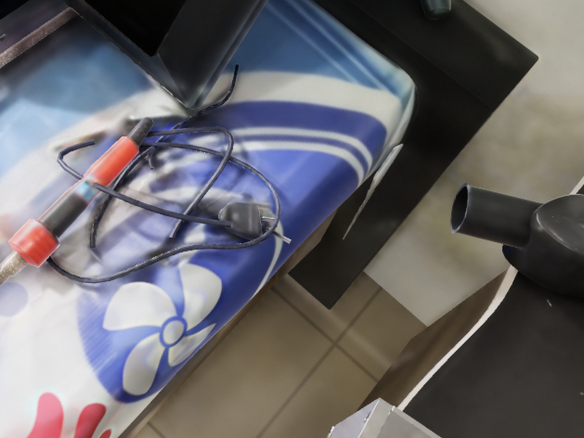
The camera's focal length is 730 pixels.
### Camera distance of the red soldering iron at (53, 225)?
The red soldering iron at (53, 225) sits 52.4 cm from the camera.

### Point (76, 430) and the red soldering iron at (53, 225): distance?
The direct distance between point (76, 430) and the red soldering iron at (53, 225) works out to 14.4 cm.

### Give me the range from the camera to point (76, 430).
The camera is separated from point (76, 430) by 50.9 cm.

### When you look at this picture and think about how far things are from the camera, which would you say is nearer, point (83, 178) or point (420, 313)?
Checking point (83, 178) against point (420, 313), the one with less depth is point (83, 178).

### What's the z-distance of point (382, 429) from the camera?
Point (382, 429) sits 28.4 cm from the camera.

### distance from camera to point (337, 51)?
From where the picture was taken, point (337, 51) is about 67.1 cm away.

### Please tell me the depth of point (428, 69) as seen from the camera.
The depth at point (428, 69) is 68.2 cm.

